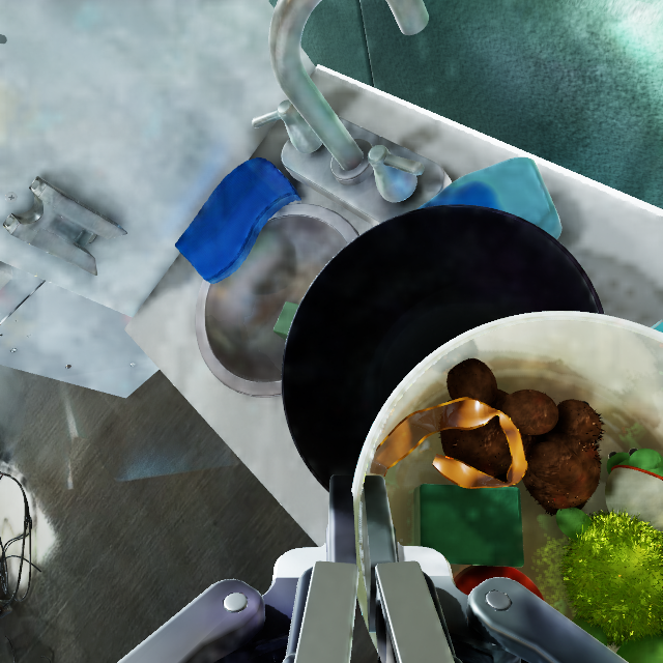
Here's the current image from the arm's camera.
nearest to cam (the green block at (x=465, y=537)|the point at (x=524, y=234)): the green block at (x=465, y=537)
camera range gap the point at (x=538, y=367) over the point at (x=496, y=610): 9.6 cm
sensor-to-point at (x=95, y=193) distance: 45.1 cm
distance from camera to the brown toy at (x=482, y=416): 18.3 cm
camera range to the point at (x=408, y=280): 36.4 cm
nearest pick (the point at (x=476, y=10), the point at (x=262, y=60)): the point at (x=262, y=60)
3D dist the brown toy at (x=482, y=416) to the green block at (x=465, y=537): 3.8 cm
